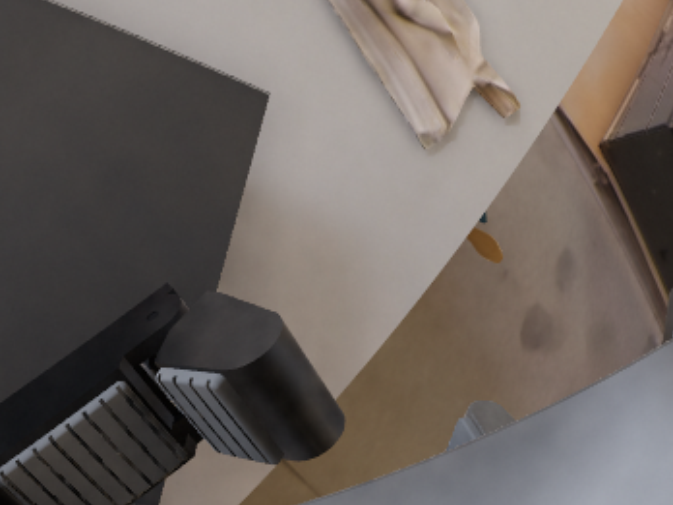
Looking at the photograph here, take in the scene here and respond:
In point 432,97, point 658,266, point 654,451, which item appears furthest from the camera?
point 658,266

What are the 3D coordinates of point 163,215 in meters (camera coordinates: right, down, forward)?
(-0.065, -0.013, 0.222)

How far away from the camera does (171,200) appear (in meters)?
0.224

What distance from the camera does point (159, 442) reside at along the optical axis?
0.332ft

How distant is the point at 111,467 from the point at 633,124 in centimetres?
182.5

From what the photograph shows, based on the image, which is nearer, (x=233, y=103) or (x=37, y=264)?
(x=37, y=264)

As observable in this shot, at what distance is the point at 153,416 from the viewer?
10.1cm

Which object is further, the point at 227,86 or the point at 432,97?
the point at 432,97

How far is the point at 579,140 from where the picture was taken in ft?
5.383

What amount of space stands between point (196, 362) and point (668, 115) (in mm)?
1748

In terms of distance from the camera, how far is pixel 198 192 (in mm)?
230

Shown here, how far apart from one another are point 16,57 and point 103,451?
0.537ft

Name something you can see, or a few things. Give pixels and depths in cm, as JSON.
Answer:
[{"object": "small folded beige cloth", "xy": [430, 33], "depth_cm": 36.2}]

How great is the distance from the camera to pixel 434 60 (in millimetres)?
362

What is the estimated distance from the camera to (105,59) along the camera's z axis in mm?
212

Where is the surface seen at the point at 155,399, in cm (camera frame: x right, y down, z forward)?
(-3.2, 2.7, 10.4)

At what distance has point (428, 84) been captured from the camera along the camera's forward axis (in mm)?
358

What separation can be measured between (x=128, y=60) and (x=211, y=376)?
171 millimetres
